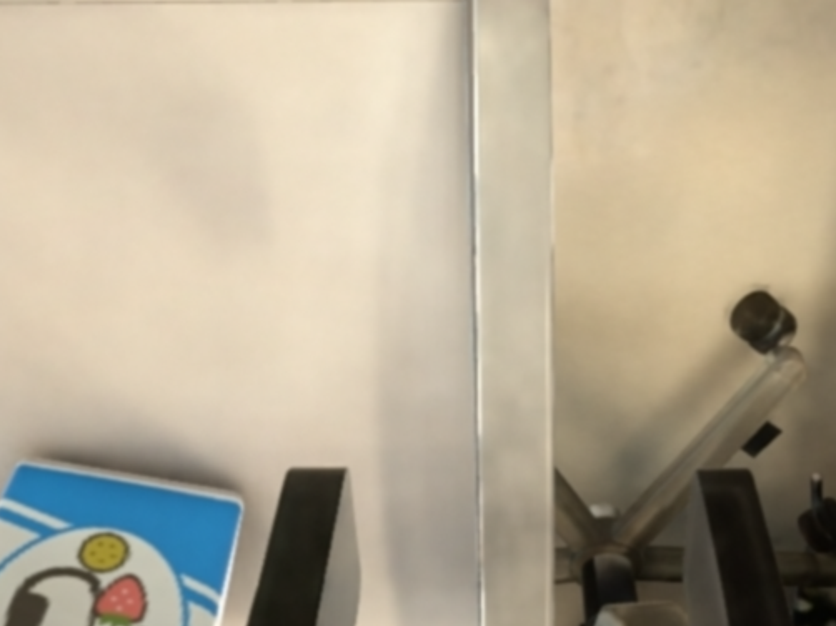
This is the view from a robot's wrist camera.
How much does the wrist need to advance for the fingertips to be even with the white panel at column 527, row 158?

0.8 inches

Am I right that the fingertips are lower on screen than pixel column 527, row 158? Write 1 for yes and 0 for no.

1

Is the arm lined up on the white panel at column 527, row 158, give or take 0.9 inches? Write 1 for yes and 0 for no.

0

